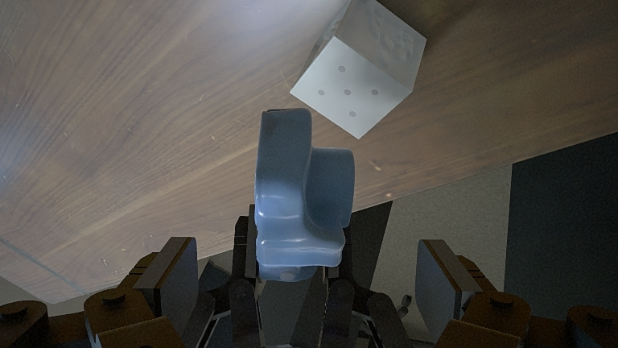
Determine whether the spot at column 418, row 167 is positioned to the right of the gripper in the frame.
yep

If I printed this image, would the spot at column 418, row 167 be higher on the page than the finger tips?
yep

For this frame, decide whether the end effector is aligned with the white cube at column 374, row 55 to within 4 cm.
nope

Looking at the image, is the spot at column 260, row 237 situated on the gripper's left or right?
left

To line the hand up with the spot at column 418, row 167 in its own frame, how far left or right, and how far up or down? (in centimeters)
8.9 to the right, then 2.2 down

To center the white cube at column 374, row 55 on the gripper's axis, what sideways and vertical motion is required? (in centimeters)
3.8 to the right, then 6.4 up

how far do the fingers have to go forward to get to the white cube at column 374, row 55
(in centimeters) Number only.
13.6

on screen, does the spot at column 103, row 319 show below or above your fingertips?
below

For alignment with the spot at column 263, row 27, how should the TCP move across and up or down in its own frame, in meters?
0.029 to the left, then 0.083 up

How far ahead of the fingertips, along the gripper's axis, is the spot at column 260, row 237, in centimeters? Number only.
4.2

